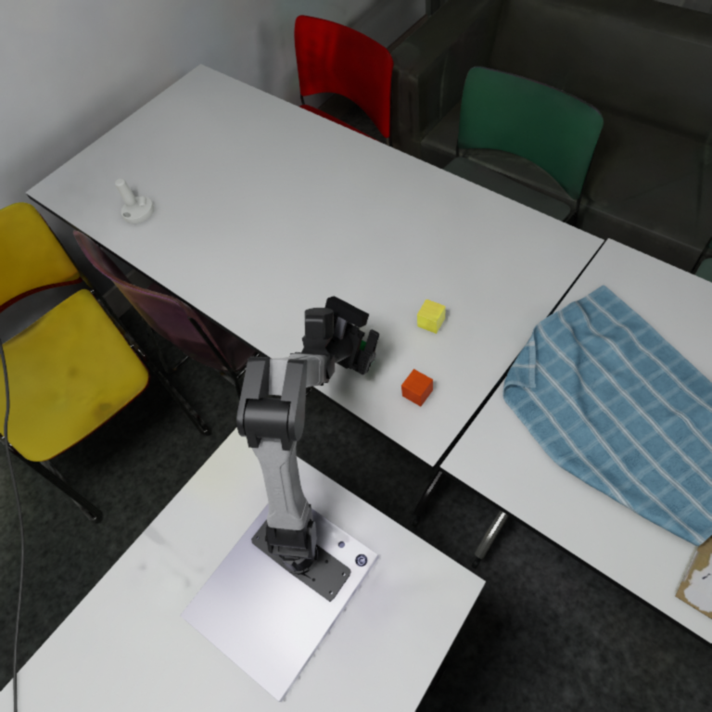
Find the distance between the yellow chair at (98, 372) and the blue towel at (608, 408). About 1.37 m
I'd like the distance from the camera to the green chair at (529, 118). About 1.95 m
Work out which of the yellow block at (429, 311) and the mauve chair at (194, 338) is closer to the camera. The yellow block
